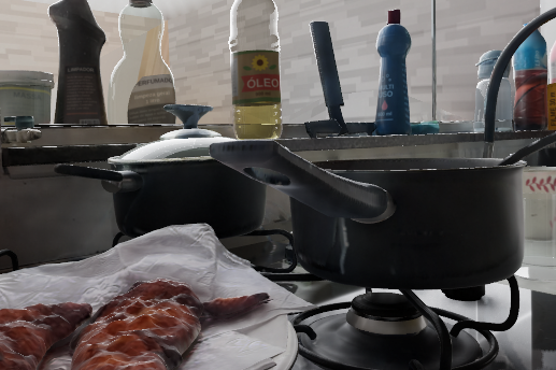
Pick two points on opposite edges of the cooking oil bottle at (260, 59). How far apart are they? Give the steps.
Physical size ≈ 7.6 cm
Opposite edges: (230, 61), (279, 59)
Size in the image = sqrt((279 - 230)^2 + (61 - 59)^2) = 49 px
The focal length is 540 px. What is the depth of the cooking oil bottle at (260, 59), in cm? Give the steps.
Distance = focal length * physical size / size in the image = 540 * 7.6 / 49 = 83.8 cm
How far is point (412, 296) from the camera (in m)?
0.32
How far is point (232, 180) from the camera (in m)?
0.51
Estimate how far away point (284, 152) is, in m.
0.19
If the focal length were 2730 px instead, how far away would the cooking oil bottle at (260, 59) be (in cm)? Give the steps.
Distance = focal length * physical size / size in the image = 2730 * 7.6 / 49 = 423.4 cm
